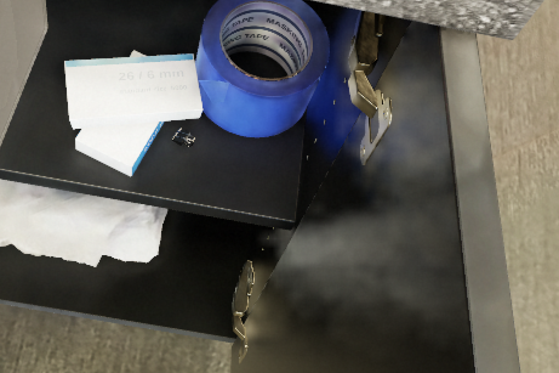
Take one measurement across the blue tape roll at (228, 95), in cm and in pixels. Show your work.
Physical size ≈ 10.5 cm
Edge pixels: (197, 52), (321, 76)
Size in pixels = √((321 - 197)² + (76 - 52)²) = 126 px
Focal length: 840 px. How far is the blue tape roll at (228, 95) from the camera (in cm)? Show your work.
Distance = focal length · physical size / size in pixels = 840 · 10.5 / 126 = 70.0 cm
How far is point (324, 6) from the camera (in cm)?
79.9
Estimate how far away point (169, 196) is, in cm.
71.5
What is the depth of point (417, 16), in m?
0.397
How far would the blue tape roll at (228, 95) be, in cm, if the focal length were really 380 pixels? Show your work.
Distance = focal length · physical size / size in pixels = 380 · 10.5 / 126 = 31.7 cm
